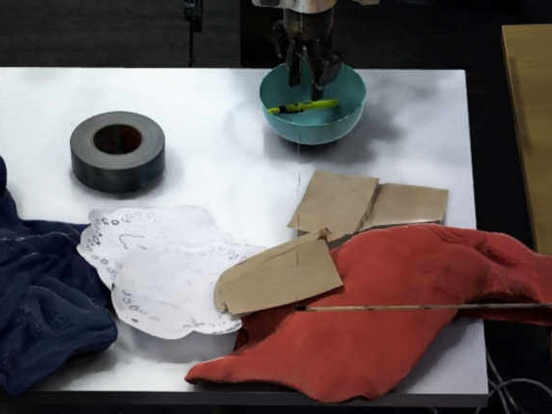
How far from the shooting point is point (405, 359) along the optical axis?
366.3 cm

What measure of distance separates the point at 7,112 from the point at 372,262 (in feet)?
2.419

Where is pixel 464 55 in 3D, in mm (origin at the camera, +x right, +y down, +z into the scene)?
(395, -319, 5462)

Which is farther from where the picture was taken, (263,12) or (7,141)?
(263,12)

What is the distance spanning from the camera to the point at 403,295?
3700 mm

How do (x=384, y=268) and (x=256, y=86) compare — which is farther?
(x=256, y=86)

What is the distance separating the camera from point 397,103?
4.161 metres

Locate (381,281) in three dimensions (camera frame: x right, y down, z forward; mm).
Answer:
(151, 106, 3711)

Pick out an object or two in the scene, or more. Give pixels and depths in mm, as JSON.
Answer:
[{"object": "grey tape roll", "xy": [143, 138], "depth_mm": 4009}, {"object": "paper doily", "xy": [161, 308], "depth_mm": 3747}, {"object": "brown paper", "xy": [247, 285], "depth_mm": 3744}]

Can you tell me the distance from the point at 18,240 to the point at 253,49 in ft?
2.463

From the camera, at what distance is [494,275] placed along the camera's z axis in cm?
375.9

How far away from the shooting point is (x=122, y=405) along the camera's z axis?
4.658 meters

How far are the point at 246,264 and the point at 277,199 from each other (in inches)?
8.56

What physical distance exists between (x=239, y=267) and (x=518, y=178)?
1.471 m

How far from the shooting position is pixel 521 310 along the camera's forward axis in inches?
148.82

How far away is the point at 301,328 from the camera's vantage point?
12.035 ft

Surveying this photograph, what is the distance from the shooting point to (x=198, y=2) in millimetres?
4329
